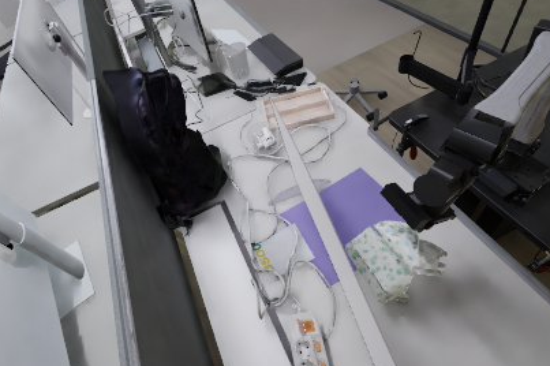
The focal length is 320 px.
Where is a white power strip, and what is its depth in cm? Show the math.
Pixel: (298, 331)
Endpoints: (290, 349), (323, 340)
Span in pixels = √((323 - 290)² + (349 - 340)²) = 34 px
Real span ≈ 7.7 cm
Depth = focal length × real span / span in pixels = 320 × 7.7 / 34 = 72.5 cm
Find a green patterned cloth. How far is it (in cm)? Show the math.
Pixel: (392, 266)
Endpoints: (364, 279), (421, 239)
Span in pixels = √((421 - 364)² + (279 - 239)²) = 70 px
Real span ≈ 15.7 cm
Depth = focal length × real span / span in pixels = 320 × 15.7 / 70 = 71.8 cm
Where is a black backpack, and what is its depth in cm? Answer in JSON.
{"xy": [163, 141], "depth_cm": 86.1}
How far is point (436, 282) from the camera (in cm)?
79.3
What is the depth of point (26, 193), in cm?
138.2
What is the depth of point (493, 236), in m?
1.416
